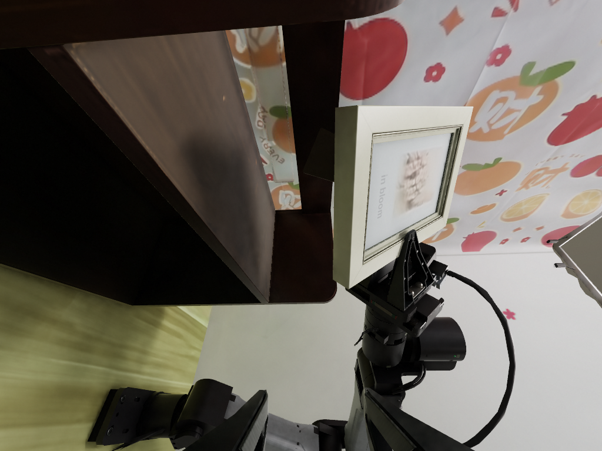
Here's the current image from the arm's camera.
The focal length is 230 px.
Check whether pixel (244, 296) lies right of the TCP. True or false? False.
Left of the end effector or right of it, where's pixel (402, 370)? Right.
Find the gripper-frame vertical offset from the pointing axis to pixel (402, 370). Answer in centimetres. Down 10.5 cm.
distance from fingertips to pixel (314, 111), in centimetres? 29.8 cm.
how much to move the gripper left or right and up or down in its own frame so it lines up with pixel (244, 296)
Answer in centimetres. Left 11.0 cm, down 2.7 cm.
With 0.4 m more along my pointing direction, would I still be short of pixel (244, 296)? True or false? False.
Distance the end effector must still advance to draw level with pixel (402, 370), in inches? 7.8 in.
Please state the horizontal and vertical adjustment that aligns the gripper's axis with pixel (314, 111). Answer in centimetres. Right 0.9 cm, up 24.6 cm.
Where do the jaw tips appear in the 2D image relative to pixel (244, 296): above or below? Below.
